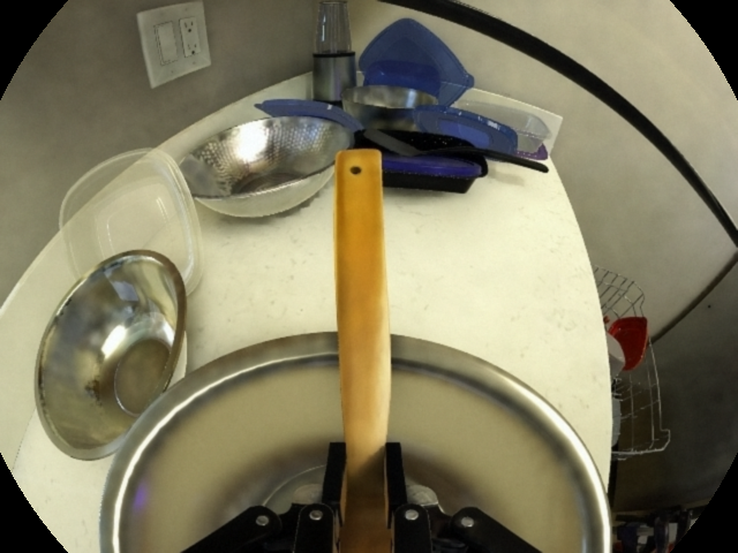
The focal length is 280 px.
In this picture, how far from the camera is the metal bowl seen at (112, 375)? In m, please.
0.199
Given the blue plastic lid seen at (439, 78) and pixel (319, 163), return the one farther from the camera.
blue plastic lid seen at (439, 78)
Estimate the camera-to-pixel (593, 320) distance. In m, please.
0.264
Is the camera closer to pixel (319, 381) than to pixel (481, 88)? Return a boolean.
true
